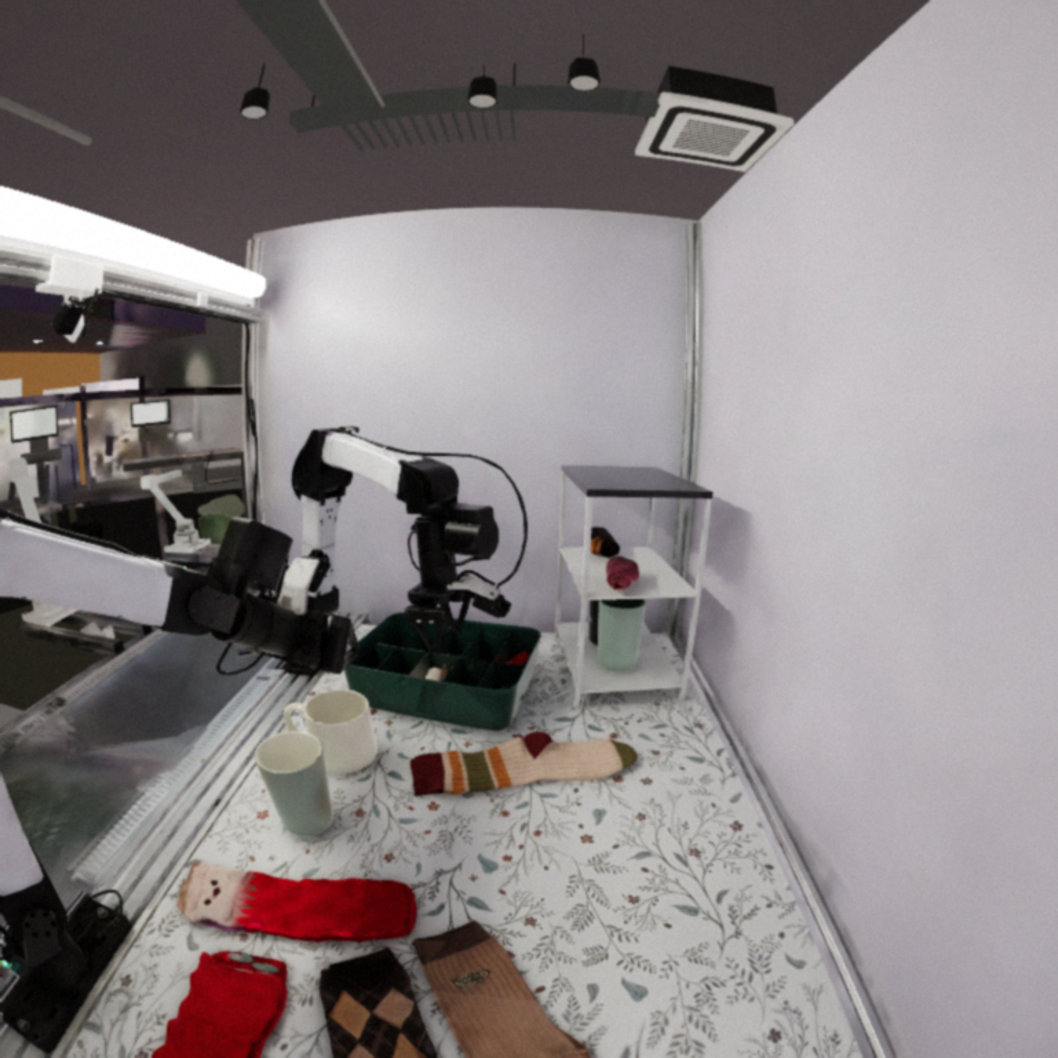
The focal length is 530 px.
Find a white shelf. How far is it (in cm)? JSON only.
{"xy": [667, 584], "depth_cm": 86.3}
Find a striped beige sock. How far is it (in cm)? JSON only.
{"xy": [554, 759], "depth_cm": 70.1}
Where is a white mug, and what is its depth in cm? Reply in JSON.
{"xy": [346, 717], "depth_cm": 73.1}
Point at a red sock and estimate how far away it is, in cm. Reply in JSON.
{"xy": [387, 900], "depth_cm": 44.0}
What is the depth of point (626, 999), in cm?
33.8
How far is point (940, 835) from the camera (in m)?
0.294
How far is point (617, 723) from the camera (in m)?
0.805
